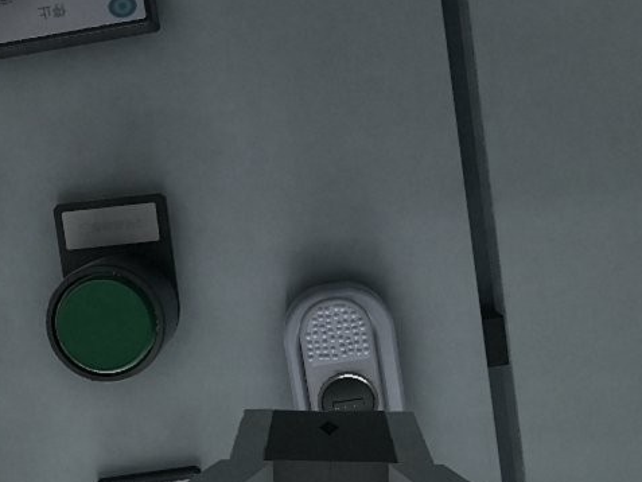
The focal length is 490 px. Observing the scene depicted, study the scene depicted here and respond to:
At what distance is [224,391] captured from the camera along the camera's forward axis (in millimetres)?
142

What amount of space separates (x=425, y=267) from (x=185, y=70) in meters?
0.086

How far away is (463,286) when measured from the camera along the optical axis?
142 millimetres

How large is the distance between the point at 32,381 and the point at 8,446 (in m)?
0.021

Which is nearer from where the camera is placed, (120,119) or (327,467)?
(327,467)

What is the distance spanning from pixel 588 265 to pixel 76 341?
140 mm

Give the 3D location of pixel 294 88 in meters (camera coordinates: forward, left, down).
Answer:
(0.131, 0.008, -0.042)

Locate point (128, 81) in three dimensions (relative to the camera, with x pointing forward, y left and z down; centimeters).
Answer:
(12.9, 5.3, -4.4)

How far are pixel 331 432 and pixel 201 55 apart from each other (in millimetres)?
100

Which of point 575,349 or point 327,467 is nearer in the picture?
point 327,467

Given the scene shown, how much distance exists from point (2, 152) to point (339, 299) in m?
0.102

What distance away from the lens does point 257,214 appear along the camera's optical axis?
0.136m

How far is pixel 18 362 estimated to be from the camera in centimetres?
13.8

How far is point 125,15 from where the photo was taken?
0.386 ft

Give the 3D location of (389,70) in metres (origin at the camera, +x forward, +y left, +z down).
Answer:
(0.132, -0.018, -0.047)

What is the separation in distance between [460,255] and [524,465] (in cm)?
6.5

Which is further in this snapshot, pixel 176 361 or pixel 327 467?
pixel 176 361

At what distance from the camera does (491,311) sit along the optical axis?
15.1cm

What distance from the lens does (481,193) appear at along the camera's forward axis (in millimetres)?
146

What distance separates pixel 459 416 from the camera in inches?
5.80

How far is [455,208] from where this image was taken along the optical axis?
5.45 inches
